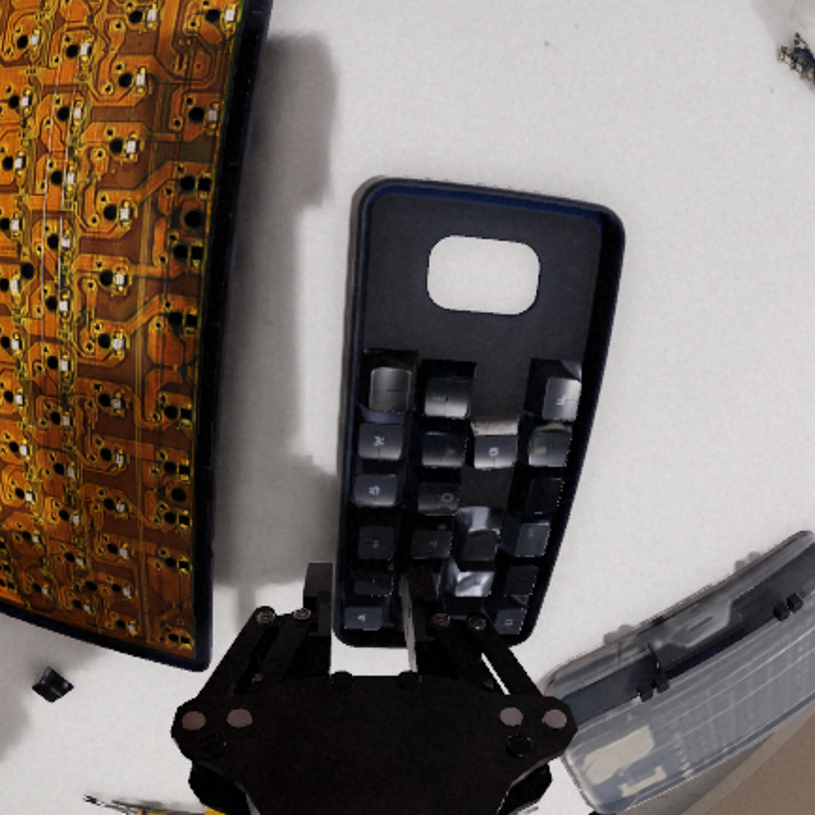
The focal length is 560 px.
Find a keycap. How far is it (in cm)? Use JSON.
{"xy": [480, 522], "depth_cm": 18.6}
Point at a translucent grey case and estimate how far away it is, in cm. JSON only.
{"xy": [791, 603], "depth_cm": 17.2}
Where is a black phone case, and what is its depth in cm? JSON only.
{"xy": [401, 322], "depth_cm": 16.7}
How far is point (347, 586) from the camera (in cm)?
20.4
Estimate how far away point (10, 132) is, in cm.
13.0
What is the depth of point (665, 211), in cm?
15.3
